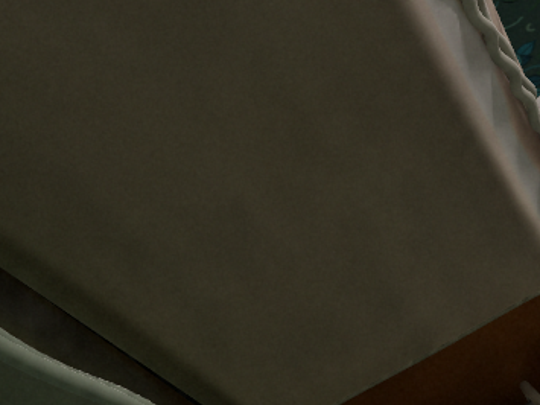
Give the depth of the spot at x=37, y=87 relative to the camera.
About 220 mm.
Does the spot at x=432, y=122 sit beyond the 100 mm mark from the camera?
yep
Tell me how far into the scene the spot at x=248, y=40 sits, measured from the camera.
Roughly 232 mm.
Would the spot at x=460, y=168 be farther from the viewpoint than the spot at x=187, y=127?
yep
